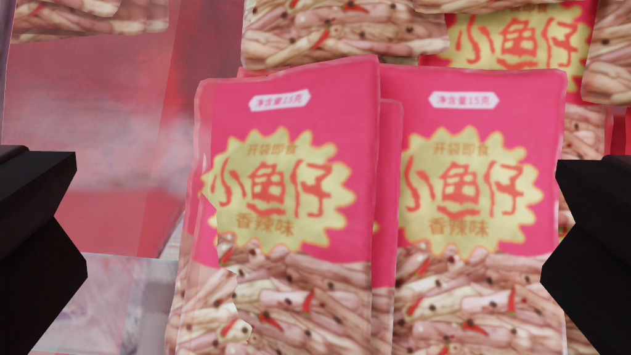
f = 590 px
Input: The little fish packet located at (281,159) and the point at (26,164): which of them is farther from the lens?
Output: little fish packet located at (281,159)
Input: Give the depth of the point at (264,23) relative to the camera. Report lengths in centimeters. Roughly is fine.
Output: 24
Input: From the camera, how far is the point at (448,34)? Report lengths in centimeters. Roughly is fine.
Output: 23
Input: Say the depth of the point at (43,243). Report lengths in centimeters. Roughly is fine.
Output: 9
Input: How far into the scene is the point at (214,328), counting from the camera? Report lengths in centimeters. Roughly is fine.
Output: 21
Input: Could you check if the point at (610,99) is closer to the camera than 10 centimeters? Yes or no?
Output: no
